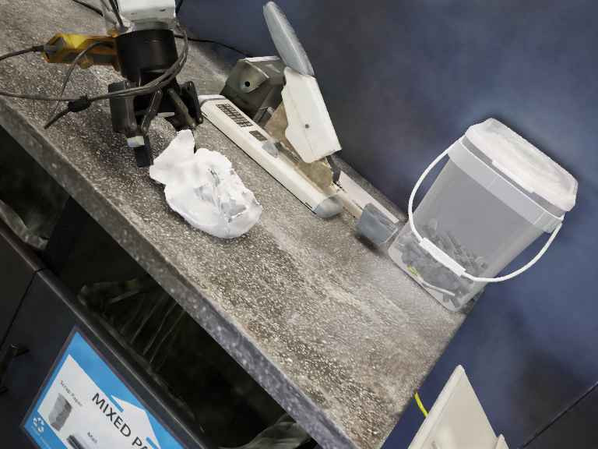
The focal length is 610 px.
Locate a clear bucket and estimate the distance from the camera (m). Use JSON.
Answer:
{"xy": [440, 239], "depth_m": 0.955}

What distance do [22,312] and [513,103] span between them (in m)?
0.867

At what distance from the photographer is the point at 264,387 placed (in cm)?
67.2

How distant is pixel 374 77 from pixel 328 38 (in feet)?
0.408

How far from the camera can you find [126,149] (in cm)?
83.5

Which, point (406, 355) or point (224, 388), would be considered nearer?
point (406, 355)

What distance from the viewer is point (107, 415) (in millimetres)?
816

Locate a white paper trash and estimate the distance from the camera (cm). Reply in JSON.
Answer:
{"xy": [203, 213], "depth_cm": 76.9}

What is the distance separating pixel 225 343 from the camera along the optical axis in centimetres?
68.5

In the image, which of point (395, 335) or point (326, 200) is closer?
point (395, 335)

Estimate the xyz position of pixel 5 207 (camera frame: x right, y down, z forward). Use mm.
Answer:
(-436, -25, 911)

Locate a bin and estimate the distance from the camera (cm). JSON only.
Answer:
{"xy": [110, 304], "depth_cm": 92.2}

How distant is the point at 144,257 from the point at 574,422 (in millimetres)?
885

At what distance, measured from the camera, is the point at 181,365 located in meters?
1.265

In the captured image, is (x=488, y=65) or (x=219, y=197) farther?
(x=488, y=65)

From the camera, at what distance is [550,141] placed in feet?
3.510

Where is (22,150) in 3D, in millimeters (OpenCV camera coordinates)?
(-550, -147, 1223)

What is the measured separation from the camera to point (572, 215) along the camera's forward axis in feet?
3.536

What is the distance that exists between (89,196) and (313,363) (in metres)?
0.332

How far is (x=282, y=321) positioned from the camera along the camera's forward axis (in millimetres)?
727
